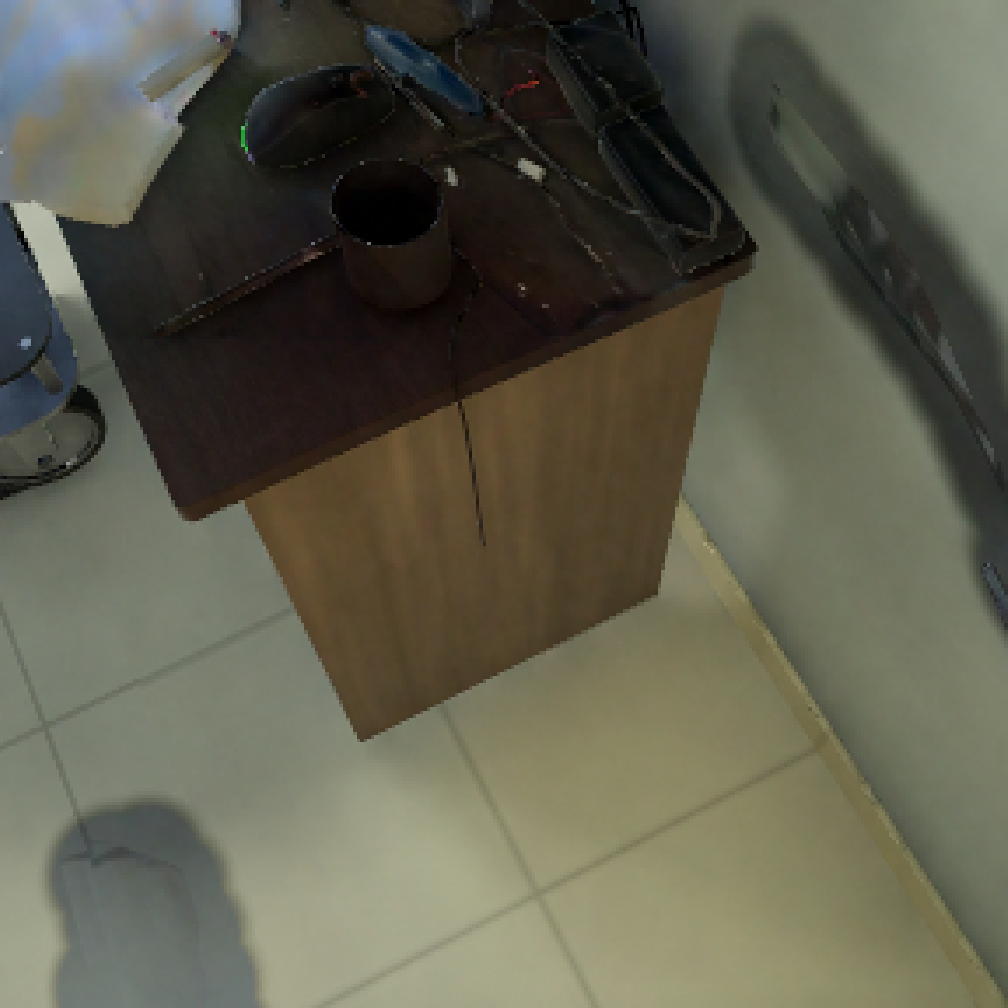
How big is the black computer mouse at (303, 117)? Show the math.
Real size ≈ 12.1 cm
Edge pixels: (245, 146), (384, 77)
Apparent size = √((384 − 245)² + (146 − 77)²) = 155 px
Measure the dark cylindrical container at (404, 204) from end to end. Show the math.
Real size ≈ 10.8 cm
Edge pixels: (373, 157), (417, 307)
Apparent size = √((417 − 373)² + (307 − 157)²) = 156 px
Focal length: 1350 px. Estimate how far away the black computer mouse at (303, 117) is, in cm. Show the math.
Depth = focal length × real size / apparent size = 1350 × 12.1 / 155 = 105.4 cm
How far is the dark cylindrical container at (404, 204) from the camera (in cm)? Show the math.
Depth = focal length × real size / apparent size = 1350 × 10.8 / 156 = 93.5 cm
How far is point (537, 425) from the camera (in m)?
1.109
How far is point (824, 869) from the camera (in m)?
1.525
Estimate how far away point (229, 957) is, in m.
1.537
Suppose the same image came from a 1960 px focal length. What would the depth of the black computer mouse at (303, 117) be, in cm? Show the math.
Depth = focal length × real size / apparent size = 1960 × 12.1 / 155 = 153.0 cm
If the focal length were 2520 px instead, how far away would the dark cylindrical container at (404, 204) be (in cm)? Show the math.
Depth = focal length × real size / apparent size = 2520 × 10.8 / 156 = 174.5 cm
